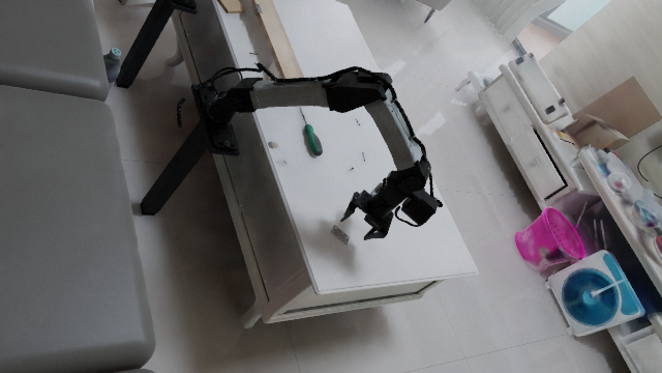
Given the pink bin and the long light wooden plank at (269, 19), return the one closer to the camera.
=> the long light wooden plank
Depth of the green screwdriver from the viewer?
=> 1.60 meters
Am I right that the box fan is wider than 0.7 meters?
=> no
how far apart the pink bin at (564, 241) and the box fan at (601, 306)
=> 0.40 meters
